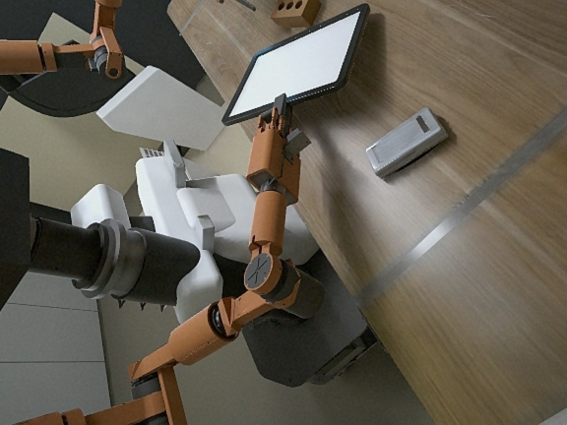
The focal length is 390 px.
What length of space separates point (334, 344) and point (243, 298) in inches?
26.34

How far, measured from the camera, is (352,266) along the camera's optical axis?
0.588 metres

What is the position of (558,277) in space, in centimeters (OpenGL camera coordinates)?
(29.8, -7.1, -42.2)

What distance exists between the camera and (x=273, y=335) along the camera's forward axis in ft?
4.109

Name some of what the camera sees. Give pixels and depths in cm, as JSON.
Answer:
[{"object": "small whiteboard", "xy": [310, 71], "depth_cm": 67.4}, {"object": "white angular panel", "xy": [167, 110], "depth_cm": 219.7}, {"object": "grey whiteboard eraser", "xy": [389, 159], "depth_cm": 56.4}]

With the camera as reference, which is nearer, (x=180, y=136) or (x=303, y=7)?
(x=303, y=7)

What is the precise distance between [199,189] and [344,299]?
522 mm

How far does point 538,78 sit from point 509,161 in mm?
114

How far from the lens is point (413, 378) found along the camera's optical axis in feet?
1.601

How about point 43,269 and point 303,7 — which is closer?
point 43,269

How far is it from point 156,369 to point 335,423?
1.099 metres

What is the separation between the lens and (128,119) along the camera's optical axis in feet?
6.993

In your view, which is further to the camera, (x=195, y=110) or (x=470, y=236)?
(x=195, y=110)

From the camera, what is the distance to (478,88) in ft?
1.766

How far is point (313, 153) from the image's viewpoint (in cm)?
70.4

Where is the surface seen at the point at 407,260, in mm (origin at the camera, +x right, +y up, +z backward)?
(171, -66, -536)

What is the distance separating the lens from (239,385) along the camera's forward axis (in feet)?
5.889

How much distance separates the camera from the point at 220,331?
520 millimetres
